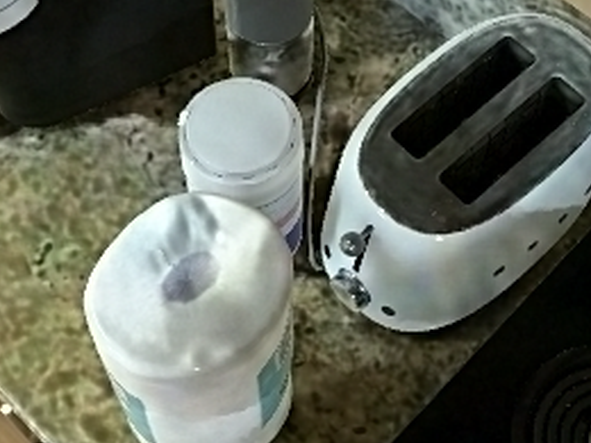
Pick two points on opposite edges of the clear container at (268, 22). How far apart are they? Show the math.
True size: about 8.5 cm
Edges: (225, 26), (313, 19)
Apparent size = sqrt((313 - 225)^2 + (26 - 19)^2) = 88 px
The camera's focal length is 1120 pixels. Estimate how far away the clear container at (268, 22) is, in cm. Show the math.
Depth = focal length * true size / apparent size = 1120 * 8.5 / 88 = 108.2 cm
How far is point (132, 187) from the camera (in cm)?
116.0
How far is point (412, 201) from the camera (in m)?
0.93
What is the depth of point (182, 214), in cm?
83.3
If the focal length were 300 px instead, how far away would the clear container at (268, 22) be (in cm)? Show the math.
Depth = focal length * true size / apparent size = 300 * 8.5 / 88 = 29.0 cm
